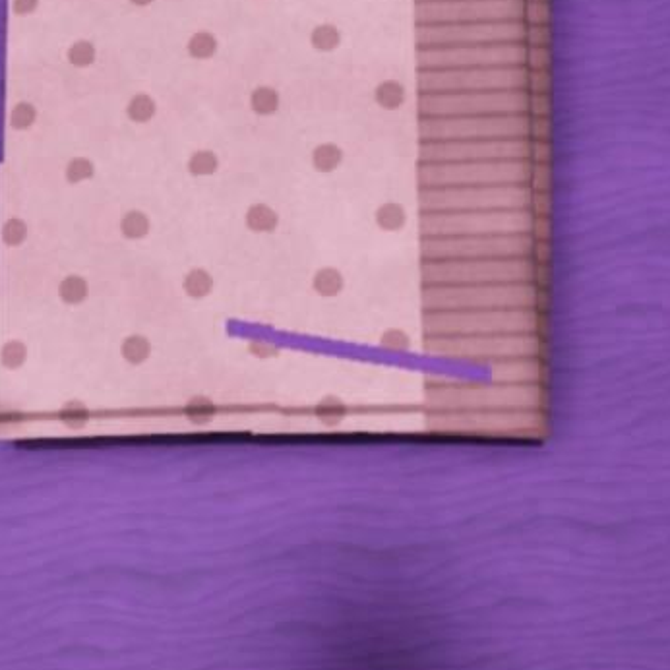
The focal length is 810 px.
What's the distance to the short trousers at pixel (376, 225) from the camera position, in m? Just the number.
0.232
Any idea how far the surface at (4, 516) is from the short trousers at pixel (376, 225), in m? Just the number.
0.139
Let me know the depth of the surface at (570, 432). Measure in m. Just the number.
0.238
the depth at the surface at (262, 587), in m? Just the number.
0.228
Estimate the distance that separates the surface at (262, 587) and the surface at (570, 432). Measure in m. Just the number.
0.100
How far from the surface at (434, 256) is the surface at (128, 514), in m? Just the number.
0.116
Distance from the surface at (548, 109) to the surface at (146, 622), in m? Just the number.
0.188
